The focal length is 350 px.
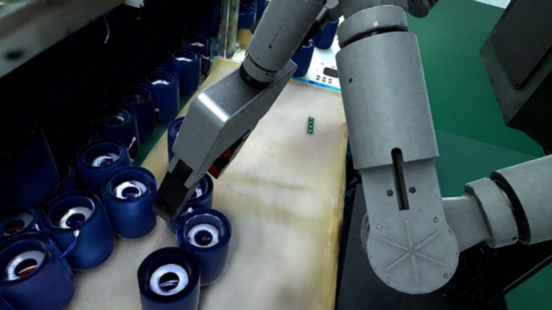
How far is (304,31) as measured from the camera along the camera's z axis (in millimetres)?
349

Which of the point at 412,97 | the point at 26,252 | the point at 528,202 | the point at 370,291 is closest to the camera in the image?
the point at 412,97

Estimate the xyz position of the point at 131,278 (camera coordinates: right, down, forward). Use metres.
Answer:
(-0.250, 0.214, 0.603)

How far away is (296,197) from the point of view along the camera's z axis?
2.632ft

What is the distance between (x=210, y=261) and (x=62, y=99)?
47.4 centimetres

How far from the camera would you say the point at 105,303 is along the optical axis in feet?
1.86

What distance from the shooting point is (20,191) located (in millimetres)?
528

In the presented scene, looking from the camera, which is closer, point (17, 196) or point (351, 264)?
point (17, 196)

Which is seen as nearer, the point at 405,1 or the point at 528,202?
the point at 528,202

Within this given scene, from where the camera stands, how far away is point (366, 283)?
1.04 metres

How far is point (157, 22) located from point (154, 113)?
485 millimetres

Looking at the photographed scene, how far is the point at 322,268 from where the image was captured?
68.5cm

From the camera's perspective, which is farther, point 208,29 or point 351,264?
point 208,29

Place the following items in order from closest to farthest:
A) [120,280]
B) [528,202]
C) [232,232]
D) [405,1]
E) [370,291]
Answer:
1. [528,202]
2. [405,1]
3. [120,280]
4. [232,232]
5. [370,291]

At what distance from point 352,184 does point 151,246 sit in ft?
3.69

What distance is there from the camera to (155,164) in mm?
799

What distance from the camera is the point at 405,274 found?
0.978 ft

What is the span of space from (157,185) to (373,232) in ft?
1.85

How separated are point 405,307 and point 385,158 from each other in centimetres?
89.8

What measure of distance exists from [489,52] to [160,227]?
79.2cm

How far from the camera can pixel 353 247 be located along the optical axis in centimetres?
112.5

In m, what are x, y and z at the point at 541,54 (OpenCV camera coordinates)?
(0.425, -0.161, 0.560)

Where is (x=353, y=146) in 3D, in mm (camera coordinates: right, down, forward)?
(68, -7, 306)
